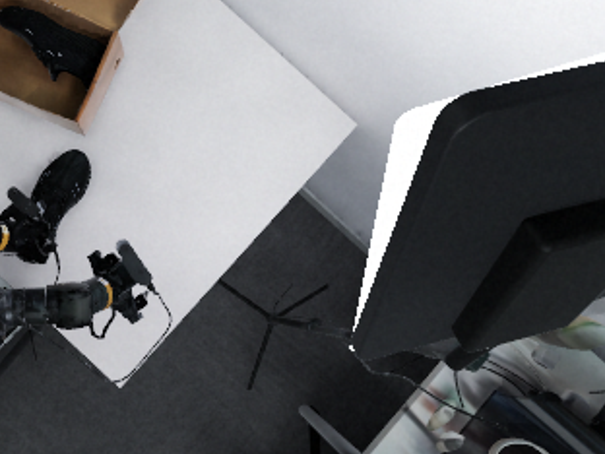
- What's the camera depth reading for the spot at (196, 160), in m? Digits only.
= 1.30
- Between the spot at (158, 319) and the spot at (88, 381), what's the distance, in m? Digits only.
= 0.83
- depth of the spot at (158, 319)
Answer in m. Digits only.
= 1.25
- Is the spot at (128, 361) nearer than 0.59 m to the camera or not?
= nope
